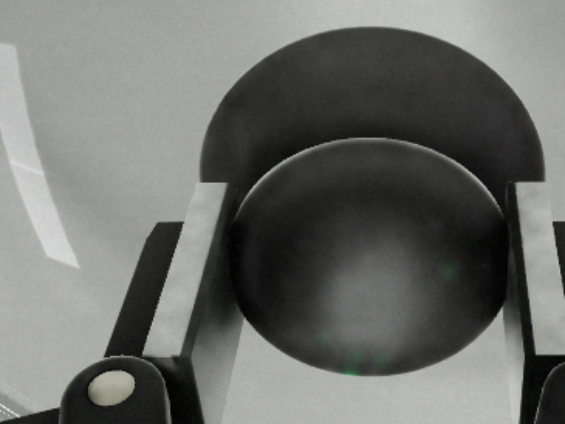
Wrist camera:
Prompt: Is the surface at (x=208, y=161) further away from the camera than the surface at (x=513, y=217)? Return a boolean.
Response: True

Prompt: Work out how far the surface at (x=462, y=268) is from the camera's viewpoint. Report lengths in centimetres. Roughly is fine. Say it as you would aloud.
Response: Fourteen centimetres

Prompt: Give me the depth of the surface at (x=293, y=273). Report lengths in centimetres. Roughly is fine. Say it as you would aloud.
Response: Fourteen centimetres

Prompt: What's the depth to the surface at (x=301, y=164) in centimetres? Roughly is fine. Say it as you would aloud.
Response: Fourteen centimetres

Prompt: i need the depth for the surface at (x=432, y=200)
Report lengths in centimetres. Roughly is fine. Say it as you would aloud.
Response: Thirteen centimetres

Prompt: Tell me the distance from the viewpoint to the surface at (x=474, y=231). Report lengths in centimetres. Roughly is fine. Say it as you would aloud.
Response: Fourteen centimetres

